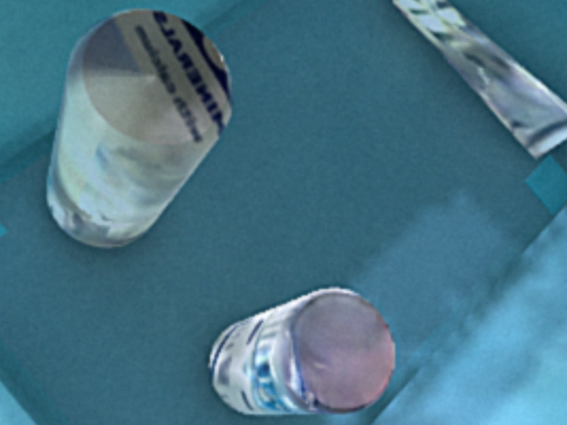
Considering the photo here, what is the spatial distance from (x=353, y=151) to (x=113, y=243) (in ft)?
0.377

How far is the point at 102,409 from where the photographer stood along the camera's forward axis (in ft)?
0.742

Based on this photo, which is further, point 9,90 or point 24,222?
point 24,222

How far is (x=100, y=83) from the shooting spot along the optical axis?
15.7 centimetres

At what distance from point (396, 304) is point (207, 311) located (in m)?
0.080

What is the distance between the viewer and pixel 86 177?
18.0cm

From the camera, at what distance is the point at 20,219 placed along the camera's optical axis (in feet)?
0.764

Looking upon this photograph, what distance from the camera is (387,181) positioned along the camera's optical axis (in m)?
0.298

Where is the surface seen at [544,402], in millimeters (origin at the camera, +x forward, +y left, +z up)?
(212, -77, -57)

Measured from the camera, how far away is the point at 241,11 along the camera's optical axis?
11.55 inches

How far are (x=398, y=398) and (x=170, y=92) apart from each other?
163mm

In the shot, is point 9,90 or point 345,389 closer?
point 345,389

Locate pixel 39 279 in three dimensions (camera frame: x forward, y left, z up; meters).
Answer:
(0.230, 0.086, -0.024)

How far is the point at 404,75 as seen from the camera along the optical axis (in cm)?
31.8

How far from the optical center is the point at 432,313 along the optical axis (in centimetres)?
28.8

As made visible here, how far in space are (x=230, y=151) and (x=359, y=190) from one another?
0.058 metres
